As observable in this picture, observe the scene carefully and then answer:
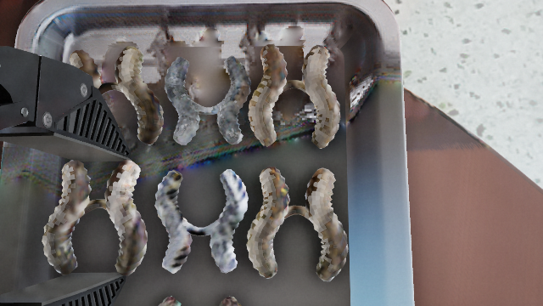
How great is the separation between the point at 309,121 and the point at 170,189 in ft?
0.27

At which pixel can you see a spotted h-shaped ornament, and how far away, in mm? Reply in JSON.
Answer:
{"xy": [175, 222], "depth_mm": 199}

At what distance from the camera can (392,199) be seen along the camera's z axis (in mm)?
189

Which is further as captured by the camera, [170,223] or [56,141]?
[170,223]

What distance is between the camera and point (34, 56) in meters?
0.13

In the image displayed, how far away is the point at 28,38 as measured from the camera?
0.682 feet

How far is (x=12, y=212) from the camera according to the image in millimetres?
193

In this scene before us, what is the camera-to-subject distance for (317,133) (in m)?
0.20

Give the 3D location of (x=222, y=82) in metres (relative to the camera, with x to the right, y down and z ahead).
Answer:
(-0.027, -0.039, 0.218)

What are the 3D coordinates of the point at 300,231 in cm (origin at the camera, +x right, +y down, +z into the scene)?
(1.5, 4.1, 20.3)

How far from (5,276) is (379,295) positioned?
0.18 metres

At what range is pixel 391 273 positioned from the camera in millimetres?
183

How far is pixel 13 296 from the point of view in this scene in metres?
0.14

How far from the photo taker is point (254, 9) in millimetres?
208

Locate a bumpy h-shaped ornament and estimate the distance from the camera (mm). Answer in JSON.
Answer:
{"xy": [54, 233], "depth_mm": 183}

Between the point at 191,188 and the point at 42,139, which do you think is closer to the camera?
the point at 42,139

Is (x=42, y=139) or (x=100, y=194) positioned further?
(x=100, y=194)

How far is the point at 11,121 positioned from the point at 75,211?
0.08m

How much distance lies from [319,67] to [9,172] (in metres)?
0.17
